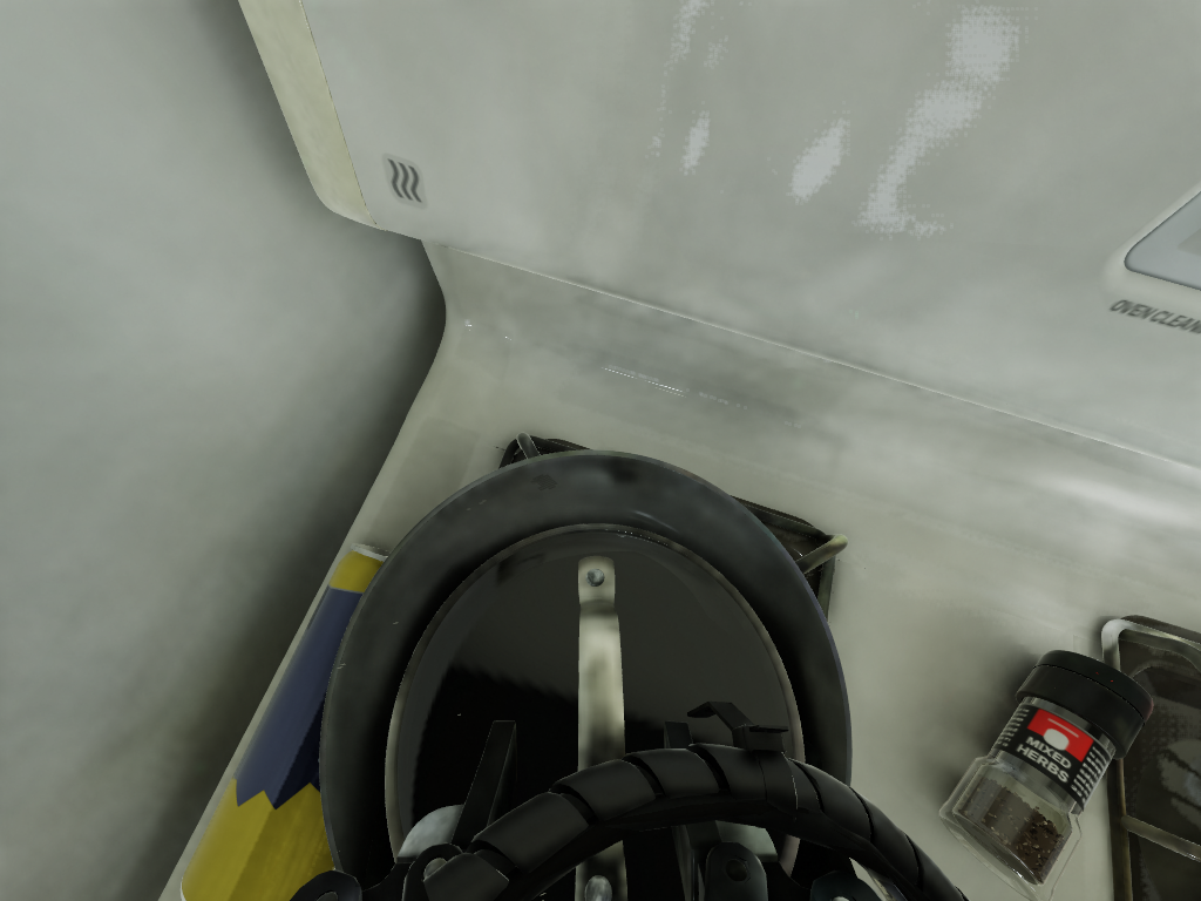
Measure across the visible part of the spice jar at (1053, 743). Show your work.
True size ≈ 12.1 cm
Opposite edges: (987, 869), (1098, 660)
Size in the image = √((1098 - 987)² + (869 - 660)²) = 237 px
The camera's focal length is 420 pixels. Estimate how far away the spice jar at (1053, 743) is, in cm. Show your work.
Depth = focal length × true size / size in the image = 420 × 12.1 / 237 = 21.4 cm
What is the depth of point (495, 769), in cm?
10.9
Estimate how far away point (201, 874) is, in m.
0.164
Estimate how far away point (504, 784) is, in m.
0.112
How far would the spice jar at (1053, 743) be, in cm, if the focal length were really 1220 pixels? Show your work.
Depth = focal length × true size / size in the image = 1220 × 12.1 / 237 = 62.3 cm
